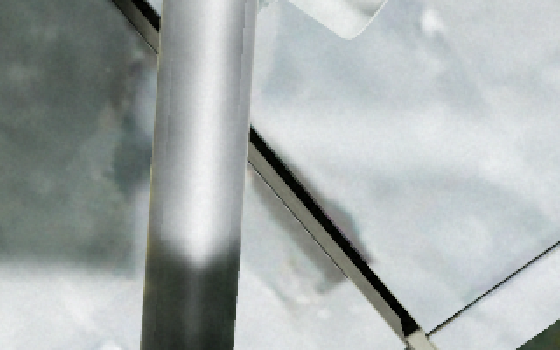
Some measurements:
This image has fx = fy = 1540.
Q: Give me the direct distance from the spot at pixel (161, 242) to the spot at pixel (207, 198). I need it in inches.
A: 0.2 in
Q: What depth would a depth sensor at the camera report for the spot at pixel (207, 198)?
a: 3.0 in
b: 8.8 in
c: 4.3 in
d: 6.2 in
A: c
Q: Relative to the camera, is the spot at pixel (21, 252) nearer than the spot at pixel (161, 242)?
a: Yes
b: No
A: b
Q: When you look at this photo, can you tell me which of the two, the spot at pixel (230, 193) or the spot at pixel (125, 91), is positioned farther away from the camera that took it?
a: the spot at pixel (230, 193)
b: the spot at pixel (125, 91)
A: b
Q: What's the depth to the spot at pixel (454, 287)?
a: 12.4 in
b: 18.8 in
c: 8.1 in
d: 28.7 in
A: a
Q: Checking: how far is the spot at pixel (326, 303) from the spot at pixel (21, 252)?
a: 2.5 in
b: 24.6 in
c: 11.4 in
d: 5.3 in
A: a
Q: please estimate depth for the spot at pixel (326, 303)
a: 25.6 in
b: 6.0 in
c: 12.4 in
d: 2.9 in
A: c
